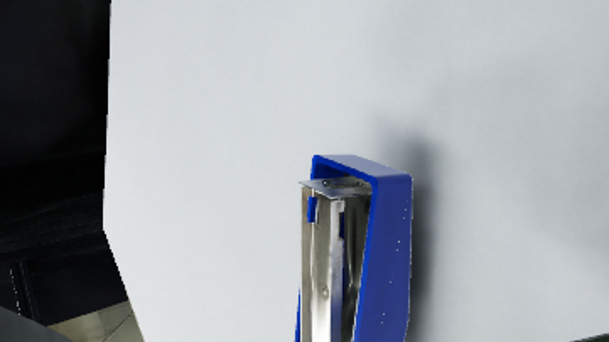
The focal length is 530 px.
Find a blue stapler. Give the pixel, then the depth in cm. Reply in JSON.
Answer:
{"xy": [350, 285], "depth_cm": 14.4}

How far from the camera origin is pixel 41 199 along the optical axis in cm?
136.5

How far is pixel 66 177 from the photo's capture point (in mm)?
1452

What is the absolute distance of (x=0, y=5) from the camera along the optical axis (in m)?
1.105

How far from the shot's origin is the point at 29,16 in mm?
1151

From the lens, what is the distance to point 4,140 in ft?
4.335

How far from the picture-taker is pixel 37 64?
1241 millimetres

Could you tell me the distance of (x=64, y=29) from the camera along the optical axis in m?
1.218
